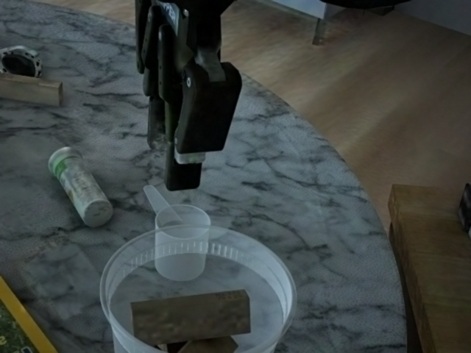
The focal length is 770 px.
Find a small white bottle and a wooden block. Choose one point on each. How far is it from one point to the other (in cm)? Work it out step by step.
Small white bottle: pixel (75, 184), depth ≈ 70.4 cm
Wooden block: pixel (26, 84), depth ≈ 85.2 cm
Gap across the image ≈ 13.9 cm
Depth gap = 85.2 - 70.4 = 14.8 cm
Straight-line distance = √(gap across the image² + depth gap²) = √(13.9² + 14.8²) = 20.3 cm
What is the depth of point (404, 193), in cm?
84.1
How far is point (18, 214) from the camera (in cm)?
70.4
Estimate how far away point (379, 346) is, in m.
0.614
